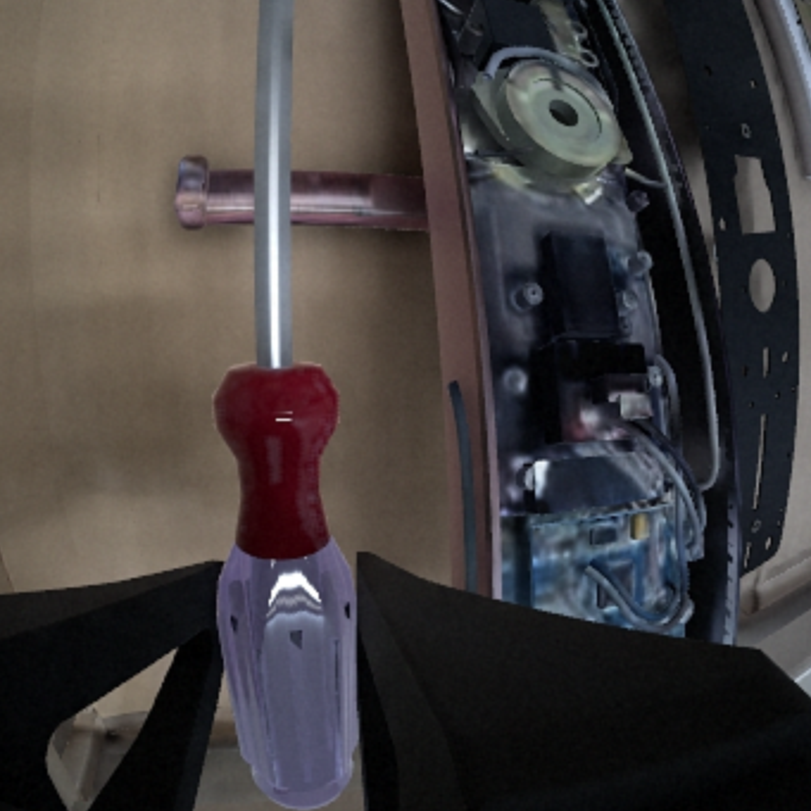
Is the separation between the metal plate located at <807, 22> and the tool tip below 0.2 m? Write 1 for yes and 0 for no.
0

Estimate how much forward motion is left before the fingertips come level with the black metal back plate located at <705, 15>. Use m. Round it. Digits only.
0.12

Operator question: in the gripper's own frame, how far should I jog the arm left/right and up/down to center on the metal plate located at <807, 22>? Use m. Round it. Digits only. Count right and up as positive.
0.31, 0.25

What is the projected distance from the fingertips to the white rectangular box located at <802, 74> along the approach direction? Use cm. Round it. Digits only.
14

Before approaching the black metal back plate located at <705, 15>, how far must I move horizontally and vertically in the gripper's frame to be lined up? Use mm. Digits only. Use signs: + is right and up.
189, 206

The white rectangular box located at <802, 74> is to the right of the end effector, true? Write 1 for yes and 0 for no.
1

